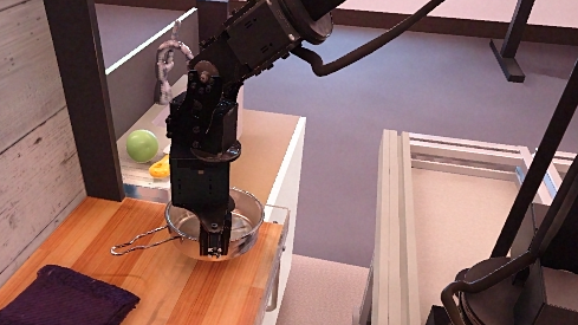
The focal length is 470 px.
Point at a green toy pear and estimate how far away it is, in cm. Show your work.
Location: (137, 141)
Endpoints: (142, 130), (142, 163)
Size in pixels = 163 - 130 = 33 px
Real size ≈ 4.0 cm
Distance = focal length · real size / size in pixels = 470 · 4.0 / 33 = 57.0 cm
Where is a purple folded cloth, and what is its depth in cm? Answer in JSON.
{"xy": [80, 323], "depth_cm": 40.2}
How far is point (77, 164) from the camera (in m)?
0.54
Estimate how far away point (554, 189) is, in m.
0.62
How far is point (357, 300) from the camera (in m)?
1.12
